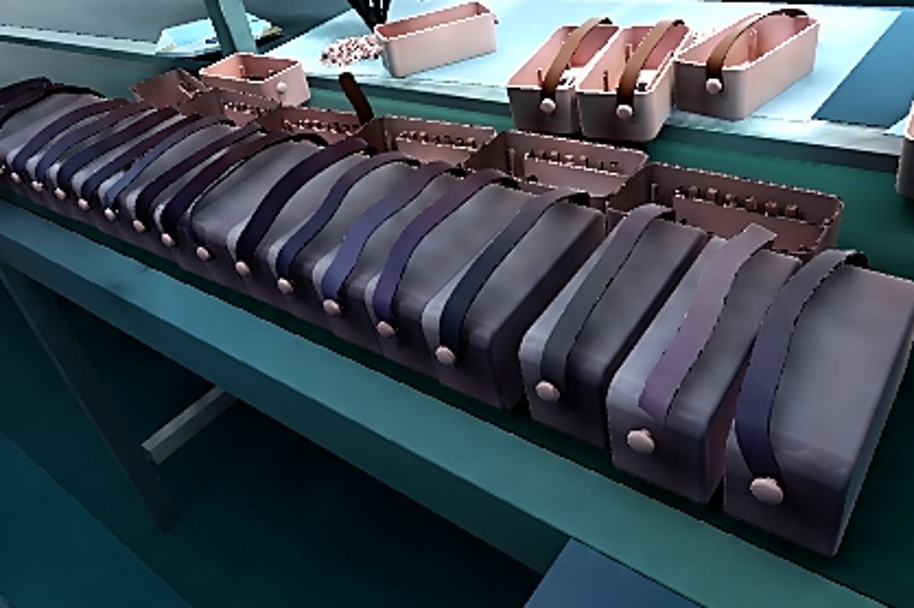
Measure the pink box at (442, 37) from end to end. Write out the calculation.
Physical span ≈ 18.2 cm
Edges: (378, 54), (498, 23)
Apparent span = √((498 - 378)² + (54 - 23)²) = 124 px
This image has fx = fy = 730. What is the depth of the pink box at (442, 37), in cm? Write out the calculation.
Distance = focal length × physical span / apparent span = 730 × 18.2 / 124 = 107.1 cm
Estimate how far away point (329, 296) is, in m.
0.585
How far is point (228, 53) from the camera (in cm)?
127.1
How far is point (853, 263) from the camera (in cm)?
48.1
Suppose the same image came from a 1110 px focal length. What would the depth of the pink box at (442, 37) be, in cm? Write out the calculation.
Distance = focal length × physical span / apparent span = 1110 × 18.2 / 124 = 162.9 cm
